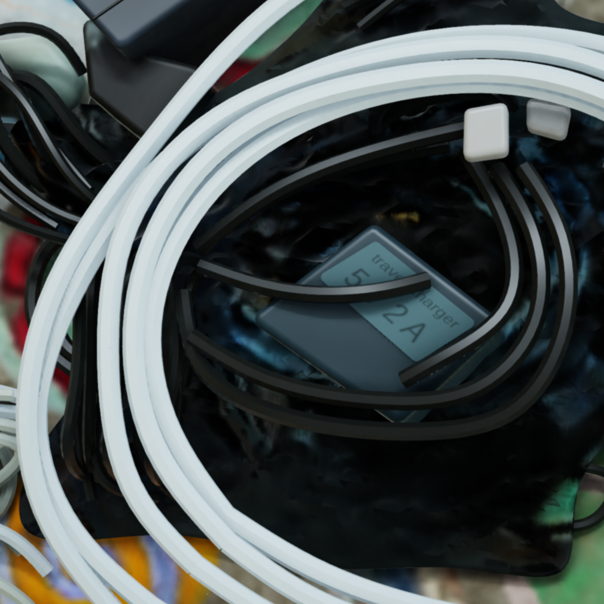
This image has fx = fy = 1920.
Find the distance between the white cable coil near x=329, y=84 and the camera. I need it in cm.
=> The scene depth at the white cable coil near x=329, y=84 is 55.6 cm.
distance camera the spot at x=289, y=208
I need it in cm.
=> The estimated depth of the spot at x=289, y=208 from the camera is 59.9 cm.
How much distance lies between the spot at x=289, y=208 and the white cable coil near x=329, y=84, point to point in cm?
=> The spot at x=289, y=208 and the white cable coil near x=329, y=84 sit about 5.7 cm from each other.
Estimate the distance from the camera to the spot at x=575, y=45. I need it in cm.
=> The spot at x=575, y=45 lies at roughly 55.4 cm from the camera.
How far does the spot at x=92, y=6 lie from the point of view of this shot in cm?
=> Relative to the camera, the spot at x=92, y=6 sits at a depth of 60.2 cm.
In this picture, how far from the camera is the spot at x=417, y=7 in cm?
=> The range from the camera to the spot at x=417, y=7 is 61.9 cm.
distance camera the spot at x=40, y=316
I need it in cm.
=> The range from the camera to the spot at x=40, y=316 is 57.5 cm.
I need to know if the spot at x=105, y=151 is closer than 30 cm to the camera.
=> no
